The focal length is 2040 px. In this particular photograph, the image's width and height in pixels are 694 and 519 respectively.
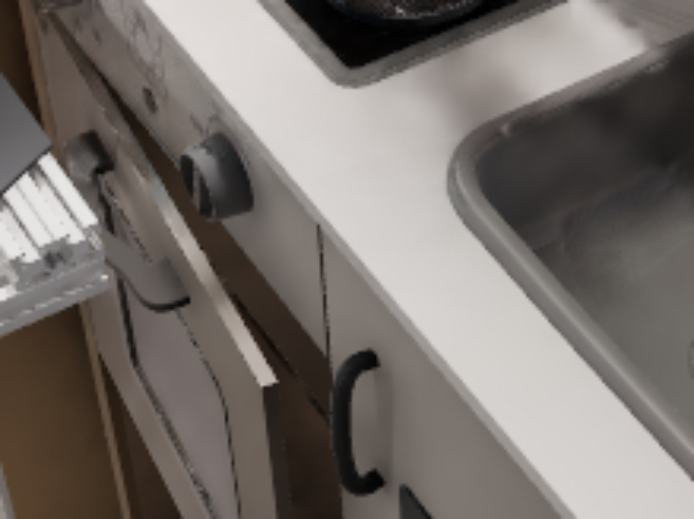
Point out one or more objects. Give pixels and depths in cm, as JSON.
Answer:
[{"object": "oven door", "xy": [175, 321], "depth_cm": 105.1}]

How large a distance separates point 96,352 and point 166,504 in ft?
0.625

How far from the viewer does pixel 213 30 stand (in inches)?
35.75

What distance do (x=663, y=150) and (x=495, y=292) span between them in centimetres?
14.9

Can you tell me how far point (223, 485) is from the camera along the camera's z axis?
3.647 feet

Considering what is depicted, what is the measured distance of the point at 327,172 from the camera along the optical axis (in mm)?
840

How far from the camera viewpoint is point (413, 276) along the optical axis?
79.7 centimetres

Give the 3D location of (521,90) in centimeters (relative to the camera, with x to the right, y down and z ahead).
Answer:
(7.4, -7.2, 87.0)

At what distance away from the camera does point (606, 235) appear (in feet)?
2.927

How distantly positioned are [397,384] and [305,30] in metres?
0.166

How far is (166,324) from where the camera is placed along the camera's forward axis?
1107 millimetres

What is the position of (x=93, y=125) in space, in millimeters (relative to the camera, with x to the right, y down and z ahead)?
(-136, -72, 1091)

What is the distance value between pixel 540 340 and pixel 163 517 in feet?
2.625

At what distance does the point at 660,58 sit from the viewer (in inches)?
34.27

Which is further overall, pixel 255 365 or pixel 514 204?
pixel 255 365

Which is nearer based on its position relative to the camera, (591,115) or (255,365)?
(591,115)

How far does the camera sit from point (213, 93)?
2.915 feet
